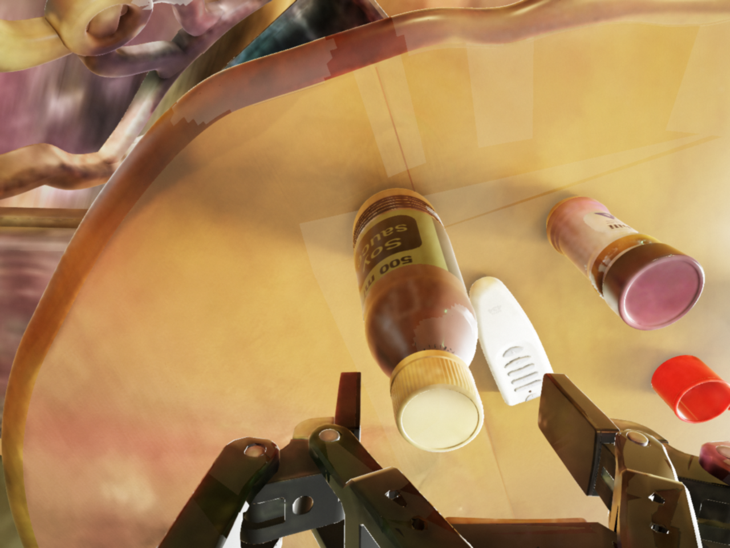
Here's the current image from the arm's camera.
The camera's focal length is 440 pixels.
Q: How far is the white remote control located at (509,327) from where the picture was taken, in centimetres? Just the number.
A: 36.7
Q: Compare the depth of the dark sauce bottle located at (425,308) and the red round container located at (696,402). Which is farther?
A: red round container
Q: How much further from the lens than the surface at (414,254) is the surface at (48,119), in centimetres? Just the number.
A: 79.8
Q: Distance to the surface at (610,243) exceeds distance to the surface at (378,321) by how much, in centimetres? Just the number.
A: 6.9
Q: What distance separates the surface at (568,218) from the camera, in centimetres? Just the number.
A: 32.2
